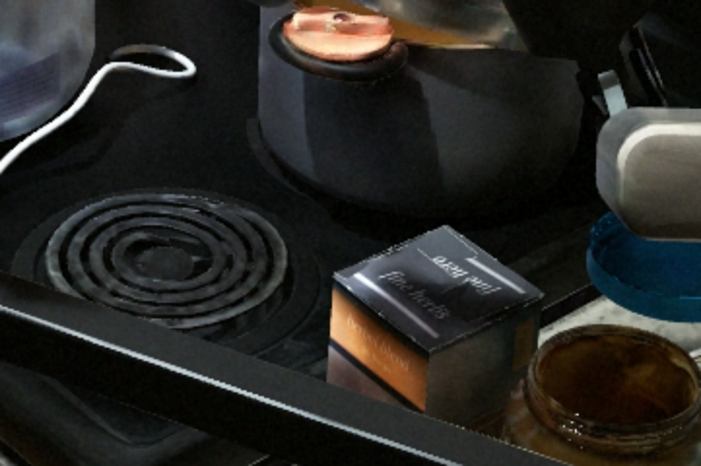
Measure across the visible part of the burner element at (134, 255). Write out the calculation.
Real size ≈ 14.8 cm
Endpoints: (48, 242), (283, 279)
Apparent size = √((283 − 48)² + (279 − 242)²) = 238 px
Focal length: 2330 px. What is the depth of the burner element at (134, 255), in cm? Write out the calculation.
Distance from the camera = focal length × real size ÷ apparent size = 2330 × 14.8 ÷ 238 = 144.9 cm
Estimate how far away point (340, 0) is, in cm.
162.9
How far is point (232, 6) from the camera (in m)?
1.738
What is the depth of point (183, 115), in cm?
160.7
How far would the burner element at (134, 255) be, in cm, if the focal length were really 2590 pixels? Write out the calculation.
Distance from the camera = focal length × real size ÷ apparent size = 2590 × 14.8 ÷ 238 = 161.1 cm
